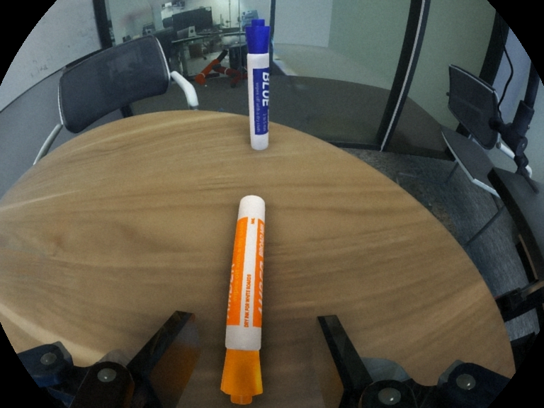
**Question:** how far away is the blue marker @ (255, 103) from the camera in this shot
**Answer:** 15.6 cm

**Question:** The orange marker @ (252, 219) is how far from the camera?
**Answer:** 12.0 cm

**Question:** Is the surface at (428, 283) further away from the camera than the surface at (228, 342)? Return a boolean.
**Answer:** True

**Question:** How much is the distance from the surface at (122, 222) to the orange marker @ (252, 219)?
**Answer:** 11.3 cm

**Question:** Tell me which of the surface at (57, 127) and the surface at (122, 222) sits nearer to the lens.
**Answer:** The surface at (122, 222)

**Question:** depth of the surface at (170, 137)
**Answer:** 21.4 cm

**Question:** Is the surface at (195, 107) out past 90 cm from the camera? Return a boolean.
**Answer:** False

